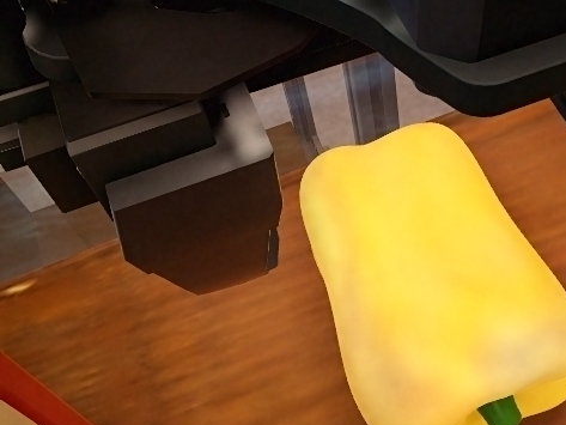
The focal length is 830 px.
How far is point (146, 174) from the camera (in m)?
0.08
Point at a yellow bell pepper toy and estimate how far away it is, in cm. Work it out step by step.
Pixel: (456, 315)
Opposite edges: (333, 316), (538, 254)
Size in pixels = sqrt((538 - 333)**2 + (316 - 254)**2) = 214 px
True size ~ 3.8 cm
Distance = focal length * true size / size in pixels = 830 * 3.8 / 214 = 14.7 cm
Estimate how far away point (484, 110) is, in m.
0.06
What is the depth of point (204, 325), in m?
0.18
